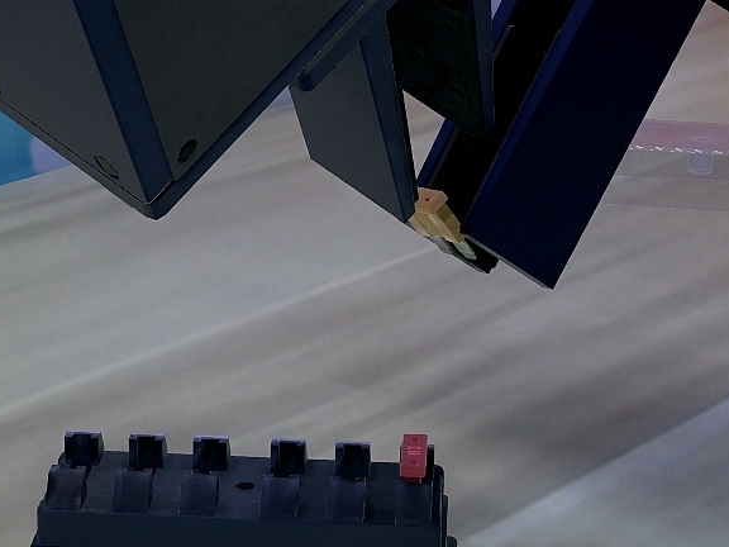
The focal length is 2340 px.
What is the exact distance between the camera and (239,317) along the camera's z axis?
698 mm

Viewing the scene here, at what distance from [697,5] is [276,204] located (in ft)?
0.99

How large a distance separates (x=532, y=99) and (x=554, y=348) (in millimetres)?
181

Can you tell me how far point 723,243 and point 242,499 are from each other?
30.8 cm

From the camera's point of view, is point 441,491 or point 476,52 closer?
point 476,52

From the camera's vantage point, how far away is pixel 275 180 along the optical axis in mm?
832

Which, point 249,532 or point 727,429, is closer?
point 249,532

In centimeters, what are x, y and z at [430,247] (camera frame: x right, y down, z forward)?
(2.2, -0.8, 76.4)

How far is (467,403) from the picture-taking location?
2.092 ft

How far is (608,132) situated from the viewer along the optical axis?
1.694 feet

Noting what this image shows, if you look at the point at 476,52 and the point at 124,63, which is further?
the point at 476,52

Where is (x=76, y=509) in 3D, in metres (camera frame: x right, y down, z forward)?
(-0.062, 0.051, 0.502)

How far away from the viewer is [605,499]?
22.83 inches

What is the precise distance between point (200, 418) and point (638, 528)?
12.7 centimetres

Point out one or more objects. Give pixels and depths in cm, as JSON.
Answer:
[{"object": "orange fuse", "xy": [432, 215], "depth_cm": 50.8}, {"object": "red fuse", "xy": [414, 458], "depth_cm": 50.6}]

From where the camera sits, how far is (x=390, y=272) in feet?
2.42

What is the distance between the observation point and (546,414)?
0.63 metres

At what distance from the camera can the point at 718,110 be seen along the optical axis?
935 millimetres
